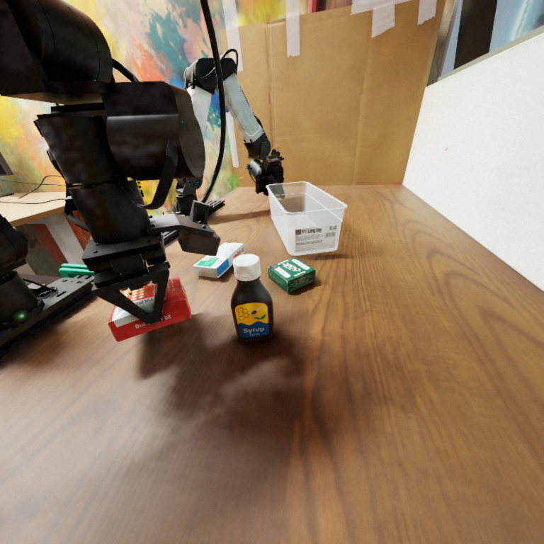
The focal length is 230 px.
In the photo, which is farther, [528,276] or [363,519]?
[528,276]

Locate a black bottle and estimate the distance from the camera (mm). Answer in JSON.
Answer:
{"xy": [260, 324], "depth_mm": 283}

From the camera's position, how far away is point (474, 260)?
0.441 m

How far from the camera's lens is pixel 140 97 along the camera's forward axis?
170 mm

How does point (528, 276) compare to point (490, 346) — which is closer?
point (490, 346)

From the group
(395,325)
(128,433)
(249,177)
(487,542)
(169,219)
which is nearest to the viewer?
(487,542)

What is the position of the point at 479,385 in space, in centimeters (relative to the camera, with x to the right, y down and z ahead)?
(21.2, 11.6, 23.2)

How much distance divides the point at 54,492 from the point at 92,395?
0.083 meters

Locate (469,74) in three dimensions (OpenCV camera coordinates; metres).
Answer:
(0.517, -0.519, 0.595)

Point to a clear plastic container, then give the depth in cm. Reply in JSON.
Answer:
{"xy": [314, 229], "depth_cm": 46.5}

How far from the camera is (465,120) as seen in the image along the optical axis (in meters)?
0.598

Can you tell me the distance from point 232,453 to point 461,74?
3.285 feet

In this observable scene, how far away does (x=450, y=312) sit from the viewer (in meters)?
0.323

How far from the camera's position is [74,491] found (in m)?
0.179

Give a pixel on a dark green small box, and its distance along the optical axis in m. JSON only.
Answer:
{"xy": [292, 270], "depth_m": 0.397}

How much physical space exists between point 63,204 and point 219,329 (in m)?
1.412

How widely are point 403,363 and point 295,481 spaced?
0.545 ft

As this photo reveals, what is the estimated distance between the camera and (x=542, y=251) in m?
0.359

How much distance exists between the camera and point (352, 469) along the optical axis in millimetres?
181

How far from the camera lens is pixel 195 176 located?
0.203 m
